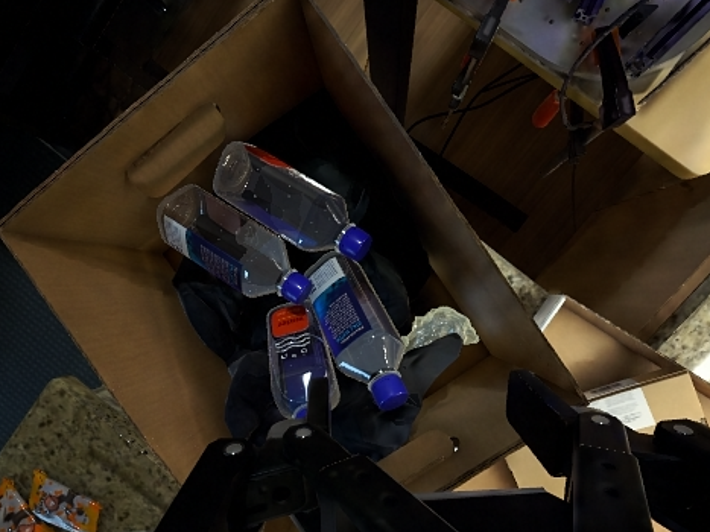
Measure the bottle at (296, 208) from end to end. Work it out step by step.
True span ~ 15.2 cm
Endpoints: (219, 161), (341, 235)
Apparent span = sqrt((341 - 219)**2 + (235 - 161)**2) = 143 px
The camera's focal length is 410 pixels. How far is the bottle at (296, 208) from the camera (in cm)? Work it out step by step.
Depth = focal length * true span / apparent span = 410 * 15.2 / 143 = 43.6 cm
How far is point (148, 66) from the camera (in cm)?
139.7
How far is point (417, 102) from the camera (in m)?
1.336
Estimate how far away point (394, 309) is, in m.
0.435
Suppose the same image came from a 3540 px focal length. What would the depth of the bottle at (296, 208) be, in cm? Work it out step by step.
Depth = focal length * true span / apparent span = 3540 * 15.2 / 143 = 376.3 cm
